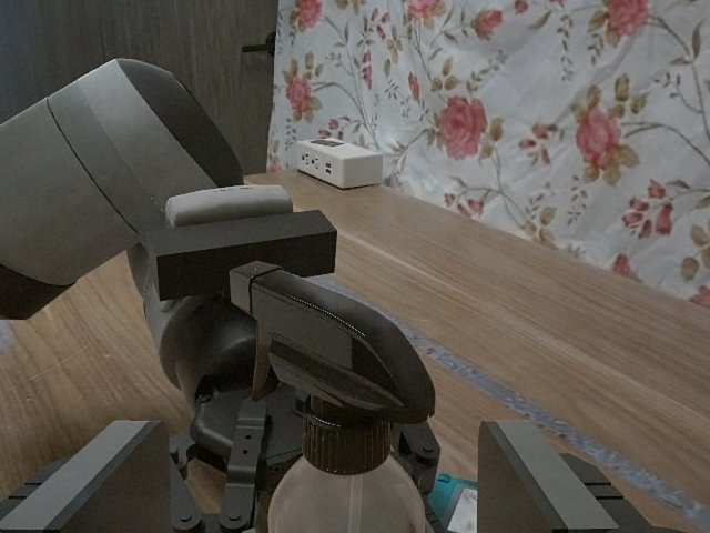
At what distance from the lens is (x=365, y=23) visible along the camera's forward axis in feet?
3.572

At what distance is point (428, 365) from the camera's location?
1.852ft

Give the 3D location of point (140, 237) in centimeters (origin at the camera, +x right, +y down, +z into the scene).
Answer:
(-12.4, -1.7, 41.1)

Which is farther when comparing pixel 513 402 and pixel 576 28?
pixel 576 28

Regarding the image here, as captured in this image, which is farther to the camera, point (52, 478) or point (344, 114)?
point (344, 114)

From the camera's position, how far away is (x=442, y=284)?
71.5 centimetres

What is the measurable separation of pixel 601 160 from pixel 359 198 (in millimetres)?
352

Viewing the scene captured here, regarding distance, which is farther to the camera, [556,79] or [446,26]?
[446,26]

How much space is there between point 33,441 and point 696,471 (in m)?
0.425

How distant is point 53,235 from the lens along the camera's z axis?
381 millimetres

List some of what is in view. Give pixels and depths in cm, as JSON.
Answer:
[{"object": "white power socket box", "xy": [321, 163], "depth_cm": 106.6}, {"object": "black spray cap", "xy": [368, 368], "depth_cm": 22.8}]

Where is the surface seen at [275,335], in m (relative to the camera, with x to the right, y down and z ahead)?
(-0.029, 0.025, 0.258)

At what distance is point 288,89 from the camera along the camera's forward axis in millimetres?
1213

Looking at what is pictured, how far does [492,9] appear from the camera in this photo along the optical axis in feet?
2.762

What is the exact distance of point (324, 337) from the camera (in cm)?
23.9

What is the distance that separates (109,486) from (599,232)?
75.8cm

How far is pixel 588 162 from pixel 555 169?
0.154ft

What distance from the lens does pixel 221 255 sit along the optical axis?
13.39 inches
